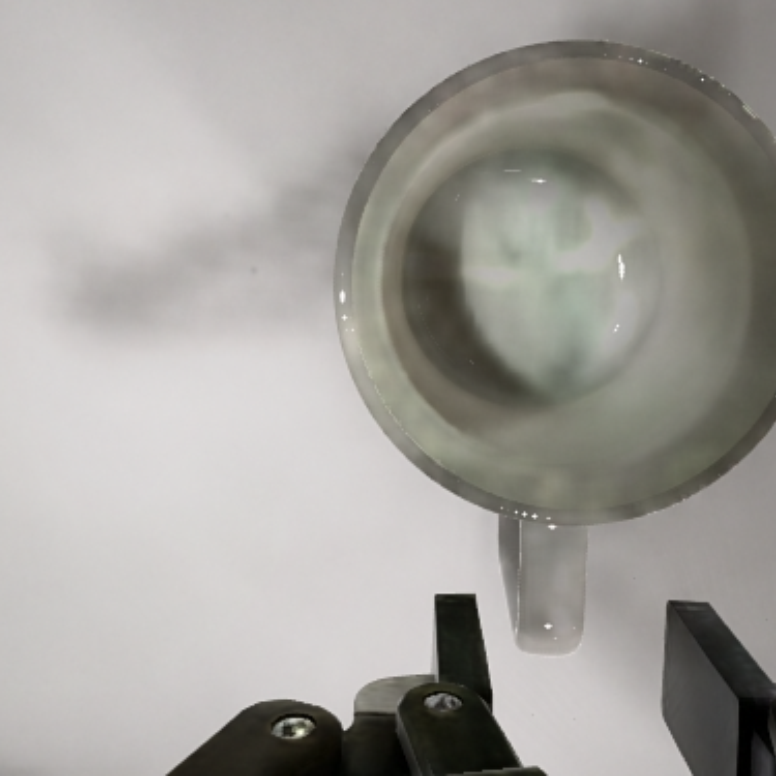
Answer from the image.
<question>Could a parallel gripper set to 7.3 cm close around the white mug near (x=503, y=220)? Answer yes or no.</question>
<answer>No.</answer>
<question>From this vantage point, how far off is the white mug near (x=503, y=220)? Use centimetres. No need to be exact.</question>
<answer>26 cm.</answer>
